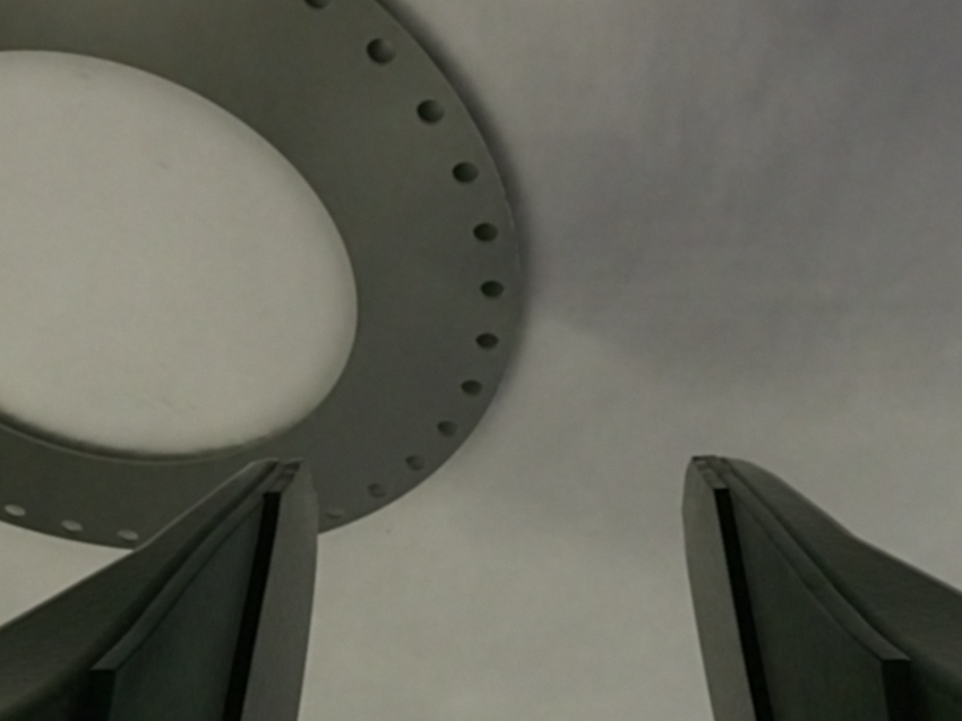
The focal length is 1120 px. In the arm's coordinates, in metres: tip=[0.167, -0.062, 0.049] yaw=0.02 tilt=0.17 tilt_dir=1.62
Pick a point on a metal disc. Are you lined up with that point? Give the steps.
Metal disc: at (248, 45)
Going straight down, the gripper lands at: (495, 226)
Error right in the picture ≈ -0.033 m
Error up in the picture ≈ 0.032 m
Picture right, in the arm's axes = (cos(yaw), sin(yaw)) = (cos(0.02), sin(0.02)) = (1.000, 0.020)
Picture up, in the arm's axes = (-sin(yaw), cos(yaw)) = (-0.020, 1.000)
Move = error right × picture right + error up × picture up = -0.033 × (1.000, 0.020) + 0.032 × (-0.020, 1.000) = (-0.034, 0.031) m
Goal = tip + move = (0.167, -0.062) + (-0.034, 0.031) = (0.133, -0.031) m
Distance to move = √((-0.034)² + 0.031²) = 0.046 m
Lined up (within 0.02 m)? 0.046 ≥ 0.02, so no
